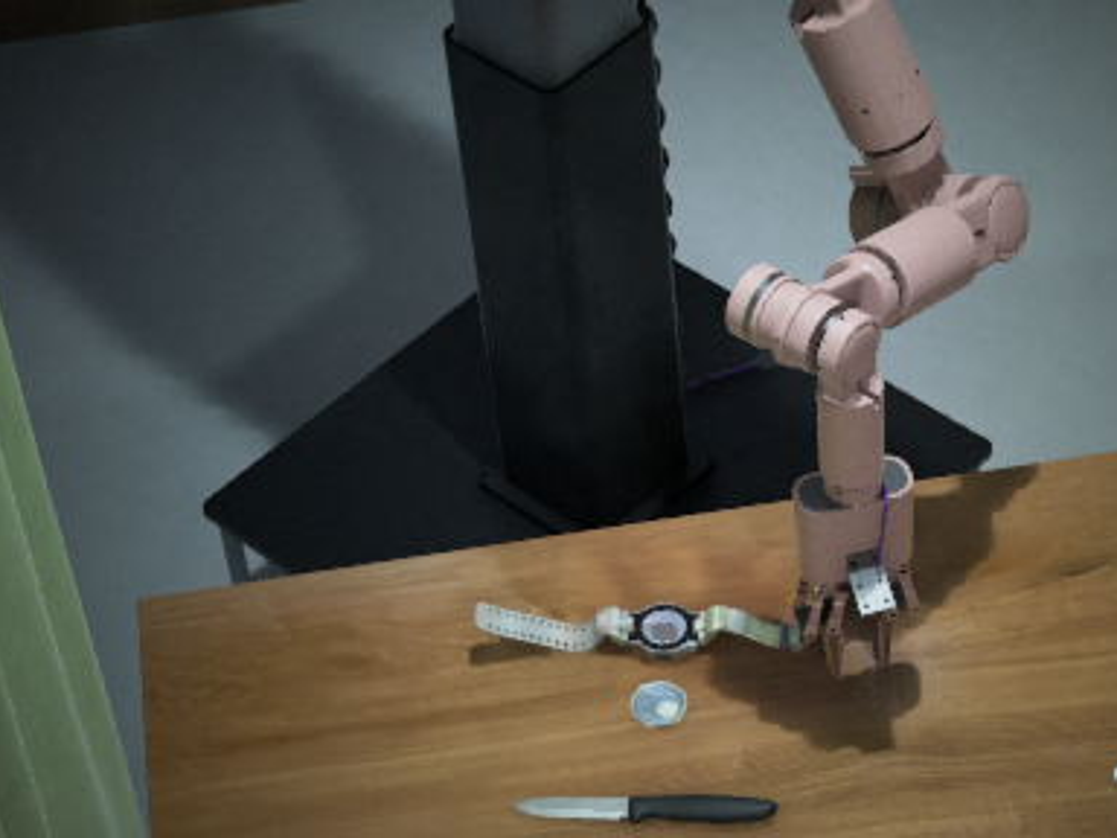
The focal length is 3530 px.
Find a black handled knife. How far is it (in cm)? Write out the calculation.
Pixel: (714, 810)
Endpoints: (521, 808), (776, 808)
Span in the image = 776 − 521 = 255 px
Actual span ≈ 19.5 cm
Depth = focal length × actual span / span in the image = 3530 × 19.5 / 255 = 269.9 cm
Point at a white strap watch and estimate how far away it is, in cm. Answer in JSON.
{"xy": [670, 635], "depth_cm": 279.1}
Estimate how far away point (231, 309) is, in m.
4.192
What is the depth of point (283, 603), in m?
2.861
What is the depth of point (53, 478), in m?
4.013
